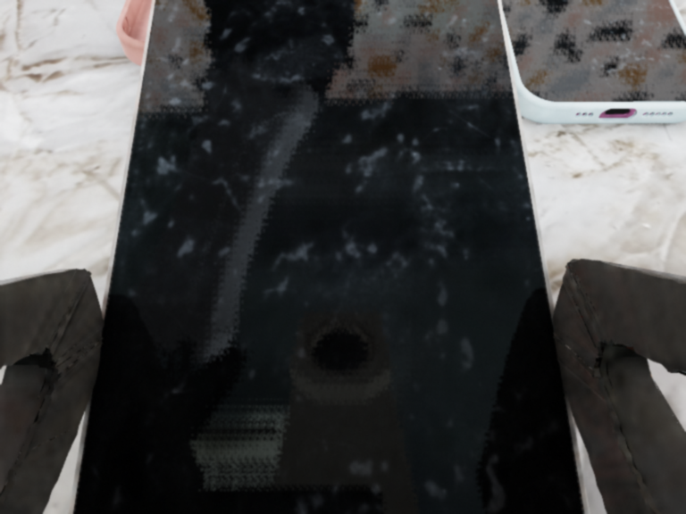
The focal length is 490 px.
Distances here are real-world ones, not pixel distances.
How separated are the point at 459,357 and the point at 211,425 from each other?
3.8 centimetres

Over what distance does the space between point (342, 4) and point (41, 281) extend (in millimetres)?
76

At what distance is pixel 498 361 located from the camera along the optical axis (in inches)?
2.91

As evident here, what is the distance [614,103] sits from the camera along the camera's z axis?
0.176 meters

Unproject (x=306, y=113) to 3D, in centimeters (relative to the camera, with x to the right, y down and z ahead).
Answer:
(-0.7, -2.6, 9.0)

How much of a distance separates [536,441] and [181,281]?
0.192ft

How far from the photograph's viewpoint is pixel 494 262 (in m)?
0.079

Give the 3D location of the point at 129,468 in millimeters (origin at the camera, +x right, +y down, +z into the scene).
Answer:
(-30, 30, 69)

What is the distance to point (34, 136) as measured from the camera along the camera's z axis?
17.8 cm

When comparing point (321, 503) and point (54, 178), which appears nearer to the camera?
point (321, 503)

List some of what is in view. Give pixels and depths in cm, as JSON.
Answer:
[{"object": "light blue phone case", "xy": [536, 111], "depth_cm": 17.9}]

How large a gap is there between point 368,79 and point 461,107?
1.8cm

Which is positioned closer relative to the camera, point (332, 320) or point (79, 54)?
point (332, 320)

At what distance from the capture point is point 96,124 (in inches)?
7.11

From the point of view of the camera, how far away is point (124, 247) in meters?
0.081

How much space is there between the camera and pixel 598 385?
62 mm

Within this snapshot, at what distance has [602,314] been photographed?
0.201ft

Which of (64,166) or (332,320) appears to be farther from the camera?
(64,166)
